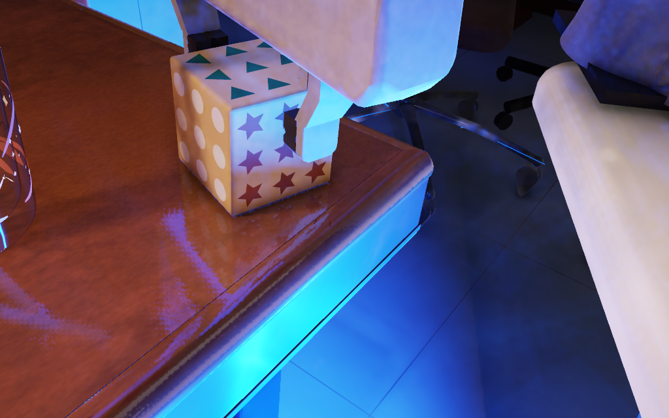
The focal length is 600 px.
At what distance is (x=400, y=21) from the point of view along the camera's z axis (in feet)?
0.56

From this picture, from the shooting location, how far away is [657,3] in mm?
435

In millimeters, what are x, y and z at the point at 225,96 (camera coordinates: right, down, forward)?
(-46, -47, 253)

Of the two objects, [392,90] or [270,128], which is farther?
[270,128]

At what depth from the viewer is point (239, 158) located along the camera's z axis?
0.860 feet

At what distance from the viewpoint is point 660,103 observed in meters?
0.45

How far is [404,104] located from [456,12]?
147.9 cm

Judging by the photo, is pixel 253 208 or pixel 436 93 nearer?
pixel 253 208

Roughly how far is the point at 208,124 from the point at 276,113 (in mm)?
31

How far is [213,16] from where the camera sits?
301mm

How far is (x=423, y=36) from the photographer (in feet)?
0.58

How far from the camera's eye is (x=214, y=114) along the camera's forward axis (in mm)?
257

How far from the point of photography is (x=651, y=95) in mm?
444

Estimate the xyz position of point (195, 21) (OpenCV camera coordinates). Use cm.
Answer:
(-6.9, -9.2, 29.6)

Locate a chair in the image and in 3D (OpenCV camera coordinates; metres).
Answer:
[419, 100], at (0.234, -0.301, 1.662)

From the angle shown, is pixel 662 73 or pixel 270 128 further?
pixel 662 73

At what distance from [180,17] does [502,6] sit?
127.7cm

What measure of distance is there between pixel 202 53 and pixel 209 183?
61 mm
